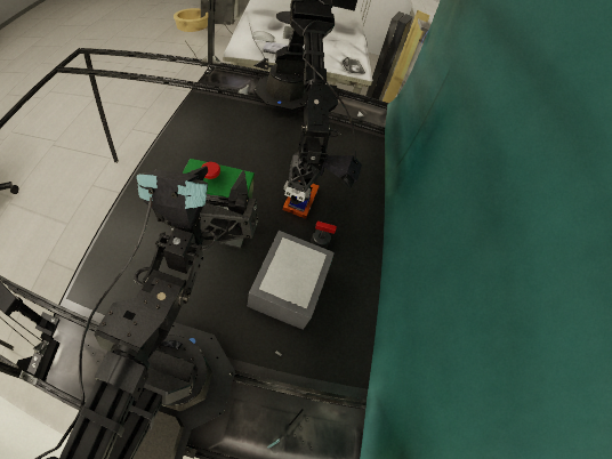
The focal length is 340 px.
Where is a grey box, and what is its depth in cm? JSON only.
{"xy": [284, 307], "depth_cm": 63.6}
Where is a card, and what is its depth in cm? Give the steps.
Pixel: (284, 281)
Opposite edges: (270, 263), (317, 282)
Size in pixels = sqrt((317 - 270)**2 + (282 - 263)**2) = 51 px
Physical size ~ 10.1 cm
Distance = focal length * physical size / size in pixels = 340 * 10.1 / 51 = 67.3 cm
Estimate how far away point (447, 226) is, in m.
0.567
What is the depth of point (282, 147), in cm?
99.2
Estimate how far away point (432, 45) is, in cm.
83.9
